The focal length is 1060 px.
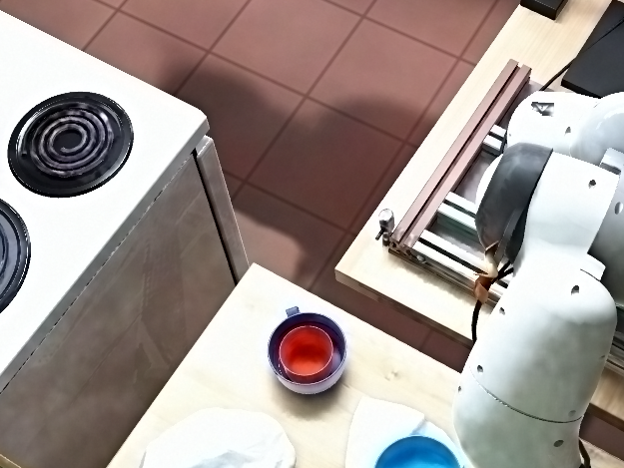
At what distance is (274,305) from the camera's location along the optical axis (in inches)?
60.29

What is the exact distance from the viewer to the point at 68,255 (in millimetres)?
1593

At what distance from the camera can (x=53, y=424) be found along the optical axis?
173.3cm

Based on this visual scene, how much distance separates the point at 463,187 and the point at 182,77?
4.536 feet

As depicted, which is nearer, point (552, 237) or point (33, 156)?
point (552, 237)

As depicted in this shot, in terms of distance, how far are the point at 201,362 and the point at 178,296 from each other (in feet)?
1.421

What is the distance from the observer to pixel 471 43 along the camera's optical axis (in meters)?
2.845

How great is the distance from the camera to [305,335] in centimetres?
146.6

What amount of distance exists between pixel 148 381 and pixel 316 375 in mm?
643

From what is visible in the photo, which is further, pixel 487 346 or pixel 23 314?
pixel 23 314

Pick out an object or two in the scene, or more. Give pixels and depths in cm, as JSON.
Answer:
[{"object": "white bag", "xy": [224, 464], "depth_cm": 133.1}]

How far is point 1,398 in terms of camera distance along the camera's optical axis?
154.5cm

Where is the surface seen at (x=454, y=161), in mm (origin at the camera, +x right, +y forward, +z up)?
(222, 1640, 114)

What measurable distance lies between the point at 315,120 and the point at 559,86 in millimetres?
1103

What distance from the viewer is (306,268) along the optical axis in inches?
100.88

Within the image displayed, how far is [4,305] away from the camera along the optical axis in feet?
5.116

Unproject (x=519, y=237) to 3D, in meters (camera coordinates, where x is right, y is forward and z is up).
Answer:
(0.174, 0.881, -0.003)

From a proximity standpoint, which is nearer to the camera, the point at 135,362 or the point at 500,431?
the point at 500,431
